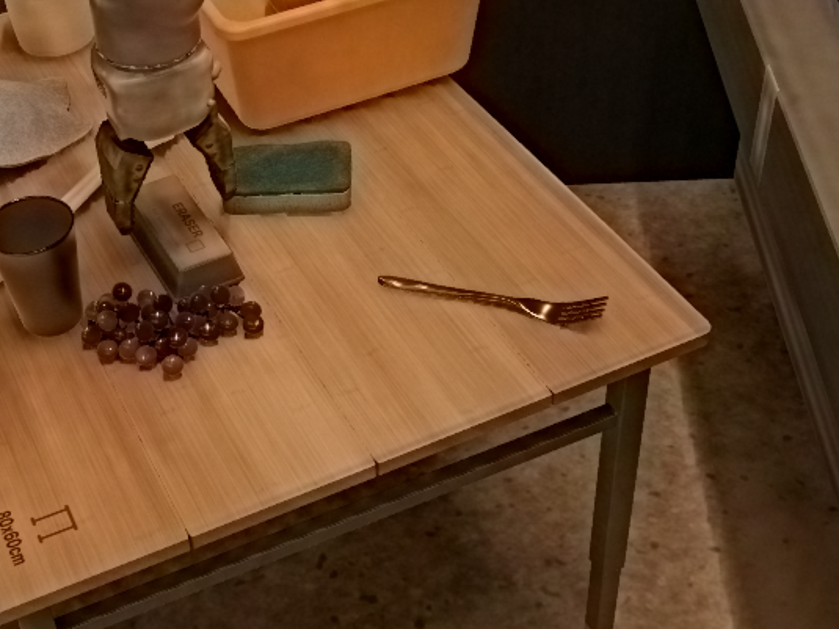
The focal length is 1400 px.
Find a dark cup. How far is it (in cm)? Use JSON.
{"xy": [35, 284], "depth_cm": 110.2}
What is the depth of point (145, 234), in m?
1.205
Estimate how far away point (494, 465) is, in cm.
115.7
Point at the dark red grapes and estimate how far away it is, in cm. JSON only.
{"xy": [165, 316], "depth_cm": 111.8}
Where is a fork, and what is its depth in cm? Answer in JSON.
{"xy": [527, 305], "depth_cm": 111.3}
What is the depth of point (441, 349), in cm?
109.6
